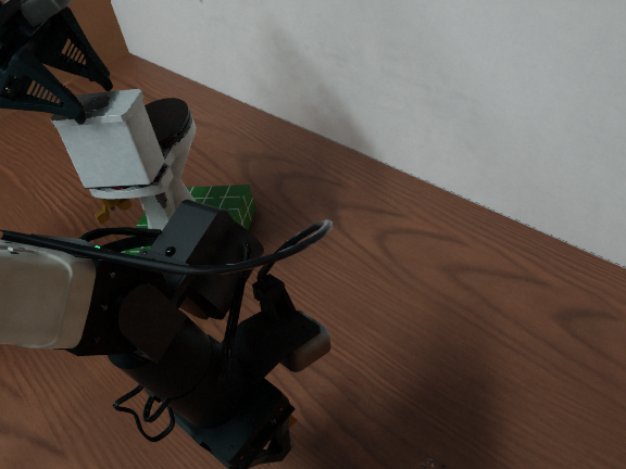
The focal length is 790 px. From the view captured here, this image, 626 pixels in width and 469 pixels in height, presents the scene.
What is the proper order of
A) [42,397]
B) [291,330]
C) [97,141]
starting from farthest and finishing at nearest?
[42,397]
[97,141]
[291,330]

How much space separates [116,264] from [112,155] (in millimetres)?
364

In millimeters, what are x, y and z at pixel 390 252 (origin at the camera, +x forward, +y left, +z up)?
(925, -90, -21)

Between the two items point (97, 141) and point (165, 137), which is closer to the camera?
point (97, 141)

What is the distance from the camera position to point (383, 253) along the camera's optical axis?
0.926 meters

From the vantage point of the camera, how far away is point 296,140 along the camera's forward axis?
45.88 inches

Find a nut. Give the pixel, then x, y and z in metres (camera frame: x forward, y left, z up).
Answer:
(99,215), at (0.868, 0.235, 0.021)

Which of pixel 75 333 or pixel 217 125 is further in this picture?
pixel 217 125

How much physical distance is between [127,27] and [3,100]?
80.7cm

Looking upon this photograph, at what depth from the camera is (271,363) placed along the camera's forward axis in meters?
0.600

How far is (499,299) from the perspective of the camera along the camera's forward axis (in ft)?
2.730

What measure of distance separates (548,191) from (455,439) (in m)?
0.302

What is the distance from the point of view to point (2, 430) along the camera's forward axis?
2.703ft

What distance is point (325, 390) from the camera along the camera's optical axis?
0.781 metres

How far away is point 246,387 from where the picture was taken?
1.967 feet

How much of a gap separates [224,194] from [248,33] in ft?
0.952

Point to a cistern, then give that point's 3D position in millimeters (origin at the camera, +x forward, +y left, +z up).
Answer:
(99,152), at (800, 217, 83)

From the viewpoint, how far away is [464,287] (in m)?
0.856

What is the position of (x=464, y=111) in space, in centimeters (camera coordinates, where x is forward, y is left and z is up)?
(89.3, -17.0, 13.8)
